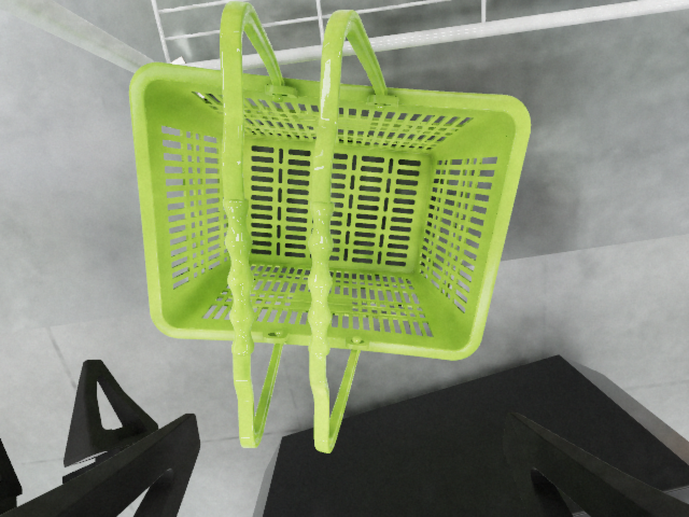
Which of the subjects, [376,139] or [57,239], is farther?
[57,239]

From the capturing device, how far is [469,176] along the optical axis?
1.093 ft

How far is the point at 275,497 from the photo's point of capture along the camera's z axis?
43.1cm

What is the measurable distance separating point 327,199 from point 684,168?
1.965 ft

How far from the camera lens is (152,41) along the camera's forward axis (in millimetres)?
405

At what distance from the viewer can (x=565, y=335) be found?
1.702ft

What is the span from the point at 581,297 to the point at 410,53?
1.521 ft

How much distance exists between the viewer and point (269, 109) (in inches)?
11.96

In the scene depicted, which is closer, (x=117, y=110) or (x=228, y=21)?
(x=228, y=21)

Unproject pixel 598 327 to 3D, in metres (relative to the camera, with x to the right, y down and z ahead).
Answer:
(0.429, 0.118, 0.514)

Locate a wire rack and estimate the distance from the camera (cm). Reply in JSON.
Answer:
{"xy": [434, 36], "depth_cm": 30.7}

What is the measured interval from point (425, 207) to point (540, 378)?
1.016ft

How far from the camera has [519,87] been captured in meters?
0.417

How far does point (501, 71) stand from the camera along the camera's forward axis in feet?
1.351

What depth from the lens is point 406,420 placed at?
1.550 feet

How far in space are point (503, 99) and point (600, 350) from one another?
0.505m

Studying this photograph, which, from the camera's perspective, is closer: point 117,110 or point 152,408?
point 117,110

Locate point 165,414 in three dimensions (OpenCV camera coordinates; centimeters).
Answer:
(-33.6, 29.1, 56.9)

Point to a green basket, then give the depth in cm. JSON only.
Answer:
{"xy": [462, 333], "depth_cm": 33.2}
